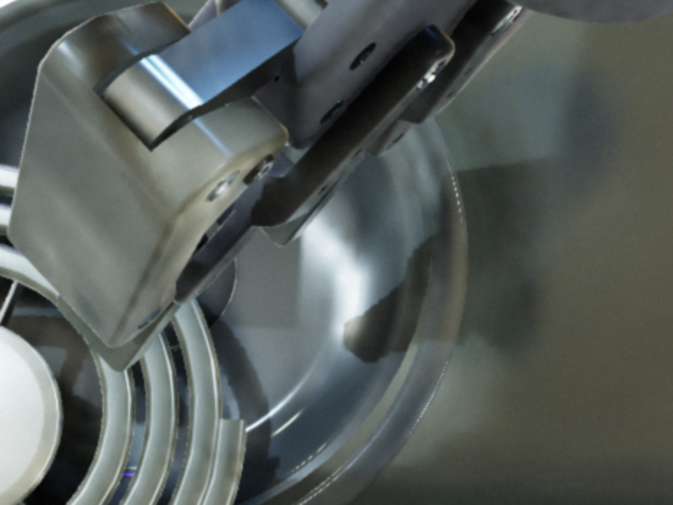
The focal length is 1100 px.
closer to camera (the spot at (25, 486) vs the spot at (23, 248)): the spot at (23, 248)
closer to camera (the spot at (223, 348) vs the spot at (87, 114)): the spot at (87, 114)
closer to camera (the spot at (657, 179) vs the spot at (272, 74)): the spot at (272, 74)
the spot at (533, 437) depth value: 30.0 centimetres
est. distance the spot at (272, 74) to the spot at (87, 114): 3.0 centimetres
